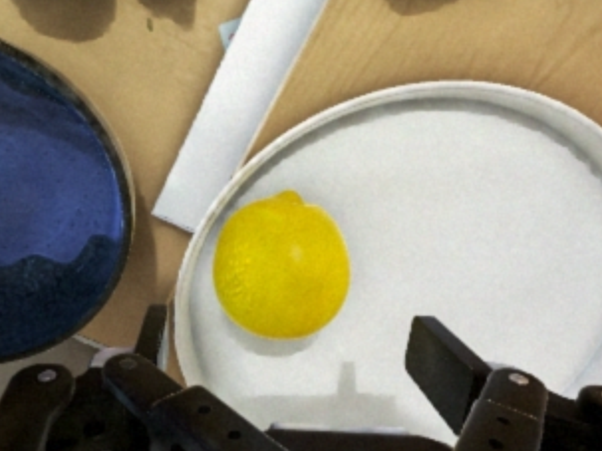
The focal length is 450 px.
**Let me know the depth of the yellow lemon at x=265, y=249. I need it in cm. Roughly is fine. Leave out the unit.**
19

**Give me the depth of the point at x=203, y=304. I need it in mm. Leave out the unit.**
258

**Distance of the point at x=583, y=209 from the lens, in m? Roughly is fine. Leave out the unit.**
0.27

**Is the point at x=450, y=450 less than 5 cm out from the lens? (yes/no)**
No

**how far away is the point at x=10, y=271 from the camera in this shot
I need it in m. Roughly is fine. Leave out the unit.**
0.25

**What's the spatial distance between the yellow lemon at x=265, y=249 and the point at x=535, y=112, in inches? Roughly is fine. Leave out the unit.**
6

